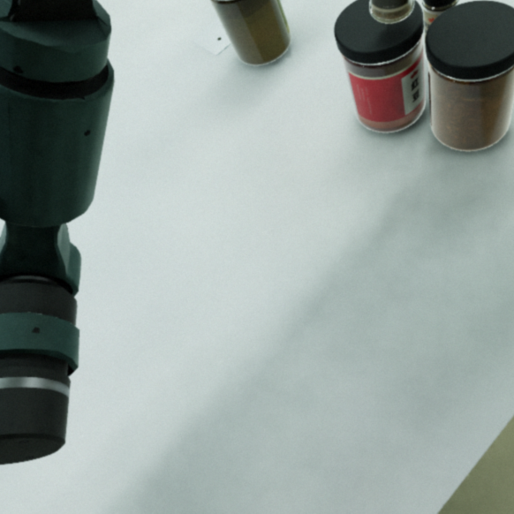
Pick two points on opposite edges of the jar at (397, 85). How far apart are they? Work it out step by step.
Real size ≈ 7.9 cm
Endpoints: (350, 95), (424, 80)
Size in pixels = √((424 − 350)² + (95 − 80)²) = 76 px
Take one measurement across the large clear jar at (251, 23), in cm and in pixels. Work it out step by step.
Real size ≈ 7.9 cm
Endpoints: (227, 34), (283, 9)
Size in pixels = √((283 − 227)² + (34 − 9)²) = 61 px
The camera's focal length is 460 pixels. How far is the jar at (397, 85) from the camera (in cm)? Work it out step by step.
Depth = focal length × real size / size in pixels = 460 × 7.9 / 76 = 47.8 cm
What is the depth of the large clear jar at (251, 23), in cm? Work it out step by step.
Depth = focal length × real size / size in pixels = 460 × 7.9 / 61 = 59.6 cm
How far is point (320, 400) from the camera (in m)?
0.410
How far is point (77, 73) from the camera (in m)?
0.193
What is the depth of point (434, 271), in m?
0.440
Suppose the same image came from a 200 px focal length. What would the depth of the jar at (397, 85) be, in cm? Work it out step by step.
Depth = focal length × real size / size in pixels = 200 × 7.9 / 76 = 20.8 cm
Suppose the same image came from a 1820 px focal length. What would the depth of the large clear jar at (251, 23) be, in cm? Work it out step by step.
Depth = focal length × real size / size in pixels = 1820 × 7.9 / 61 = 235.7 cm
